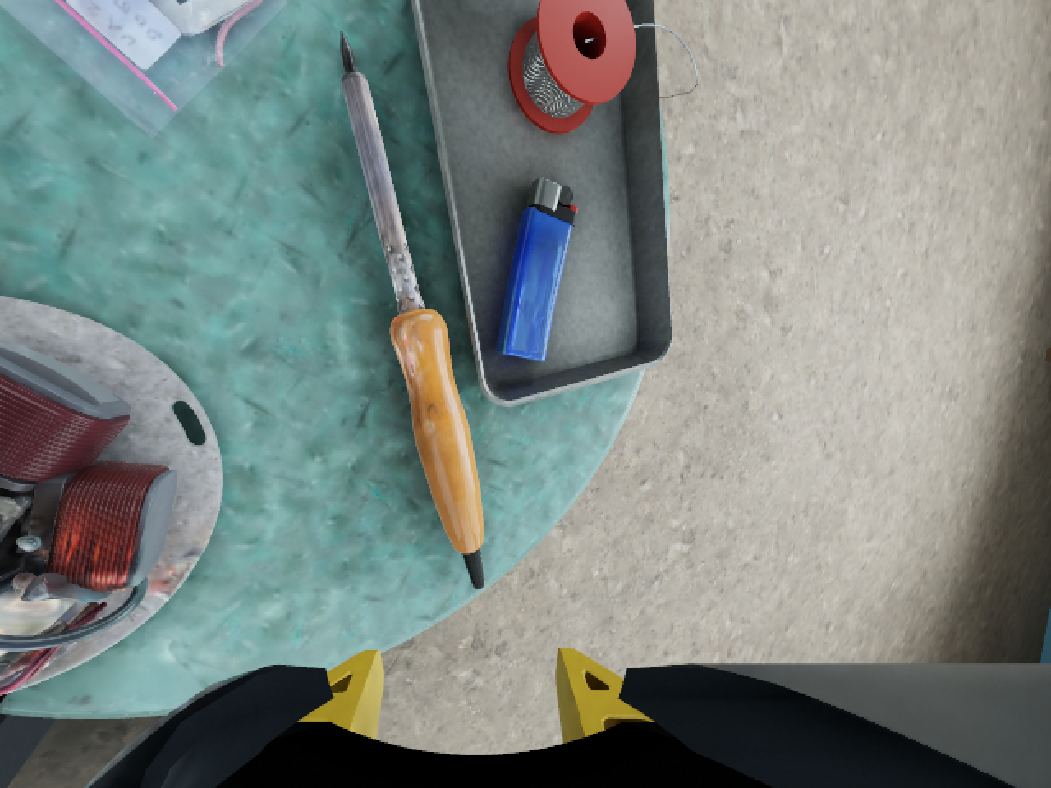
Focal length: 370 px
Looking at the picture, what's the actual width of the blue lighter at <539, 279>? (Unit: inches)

About 1.0 inches

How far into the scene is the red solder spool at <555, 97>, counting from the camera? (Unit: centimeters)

About 15.9 centimeters

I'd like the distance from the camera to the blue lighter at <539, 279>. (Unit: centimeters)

About 17.2 centimeters

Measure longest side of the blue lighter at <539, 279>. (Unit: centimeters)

About 7.9 centimeters

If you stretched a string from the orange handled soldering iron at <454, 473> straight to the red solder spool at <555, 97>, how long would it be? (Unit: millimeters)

About 167 millimeters

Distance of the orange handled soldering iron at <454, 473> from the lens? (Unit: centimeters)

About 15.9 centimeters

